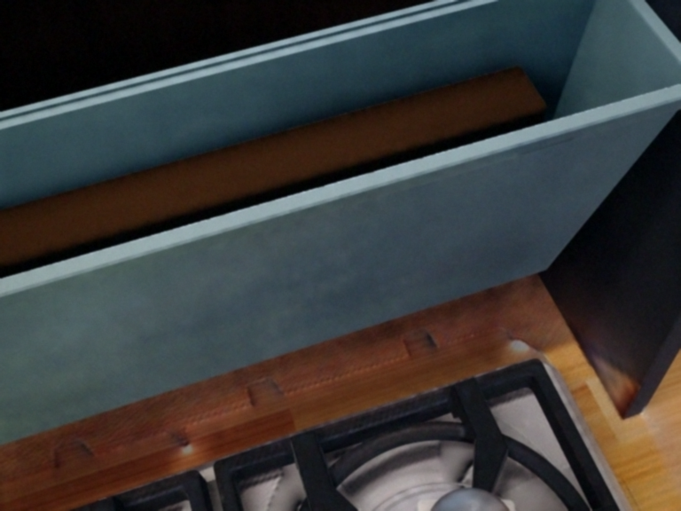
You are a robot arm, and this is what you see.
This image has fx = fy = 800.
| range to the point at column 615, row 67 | 23.7 cm |
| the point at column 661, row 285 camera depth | 26.6 cm |
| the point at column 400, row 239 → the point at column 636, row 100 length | 7.4 cm |
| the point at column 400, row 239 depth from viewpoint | 23.3 cm |
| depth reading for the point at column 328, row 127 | 23.7 cm |
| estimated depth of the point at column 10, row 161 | 21.3 cm |
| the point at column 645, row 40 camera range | 22.1 cm |
